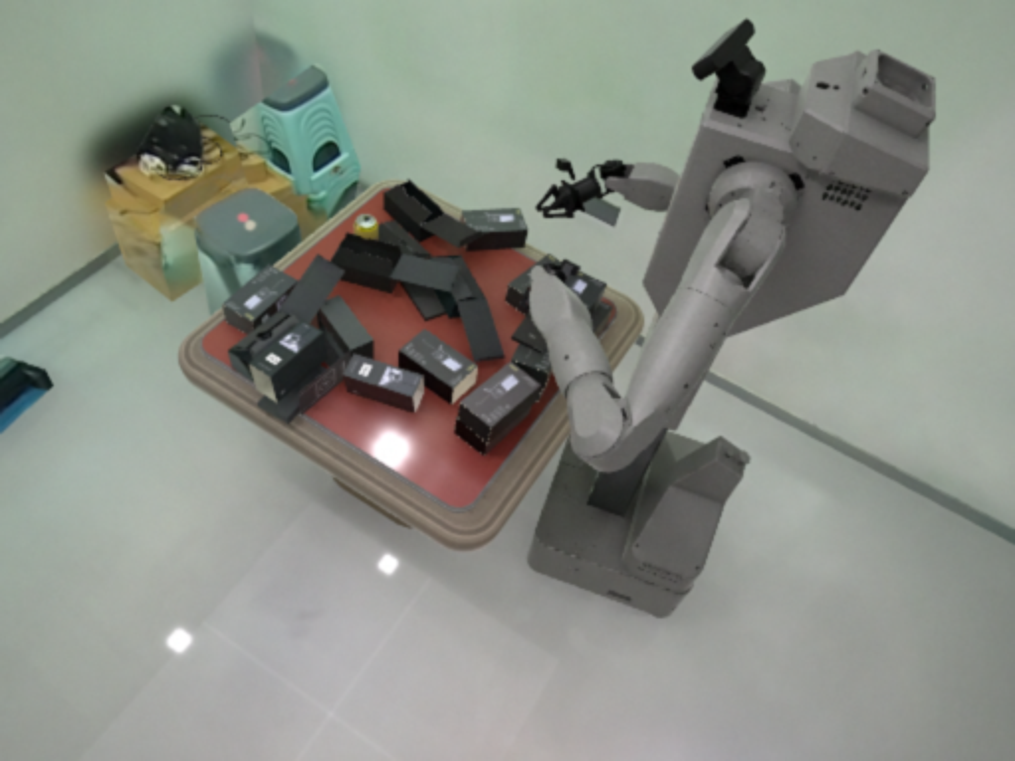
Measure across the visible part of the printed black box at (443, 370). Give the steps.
Physical span: about 19.3 cm
Edges: (406, 344), (468, 388)
Span in pixels = sqrt((468 - 406)^2 + (388 - 344)^2) = 76 px
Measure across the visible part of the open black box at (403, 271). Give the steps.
Physical span: about 33.6 cm
Edges: (333, 253), (453, 285)
Span in pixels = sqrt((453 - 333)^2 + (285 - 253)^2) = 124 px
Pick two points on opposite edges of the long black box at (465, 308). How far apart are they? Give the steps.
Physical span: about 11.4 cm
Edges: (448, 318), (485, 298)
Span in pixels = sqrt((485 - 448)^2 + (318 - 298)^2) = 42 px
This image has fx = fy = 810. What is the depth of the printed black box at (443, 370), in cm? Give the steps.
Depth = focal length * physical span / span in pixels = 810 * 19.3 / 76 = 205.7 cm
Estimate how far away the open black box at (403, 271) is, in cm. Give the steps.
Depth = focal length * physical span / span in pixels = 810 * 33.6 / 124 = 219.5 cm
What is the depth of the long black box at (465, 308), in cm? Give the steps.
Depth = focal length * physical span / span in pixels = 810 * 11.4 / 42 = 219.9 cm
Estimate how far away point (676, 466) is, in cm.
238.9
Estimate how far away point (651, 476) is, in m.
2.508
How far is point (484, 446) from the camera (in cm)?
193.2
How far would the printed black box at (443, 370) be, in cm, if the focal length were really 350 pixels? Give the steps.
Depth = focal length * physical span / span in pixels = 350 * 19.3 / 76 = 88.9 cm
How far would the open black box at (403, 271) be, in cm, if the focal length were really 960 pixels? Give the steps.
Depth = focal length * physical span / span in pixels = 960 * 33.6 / 124 = 260.1 cm
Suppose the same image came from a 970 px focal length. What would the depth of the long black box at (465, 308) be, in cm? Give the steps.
Depth = focal length * physical span / span in pixels = 970 * 11.4 / 42 = 263.3 cm
